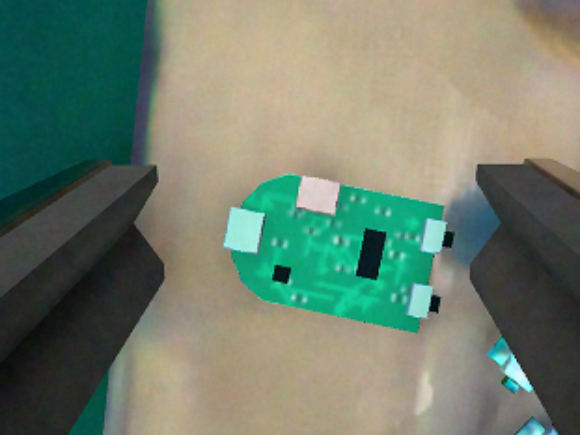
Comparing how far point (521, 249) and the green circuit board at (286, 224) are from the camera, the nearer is point (521, 249).
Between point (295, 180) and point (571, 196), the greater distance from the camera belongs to point (295, 180).
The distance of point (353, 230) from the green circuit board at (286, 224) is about 0.5 inches.
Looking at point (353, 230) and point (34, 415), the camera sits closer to point (34, 415).
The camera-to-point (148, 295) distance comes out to 4.3 inches.
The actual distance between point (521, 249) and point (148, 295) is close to 2.2 inches.
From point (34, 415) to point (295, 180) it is 2.9 inches.
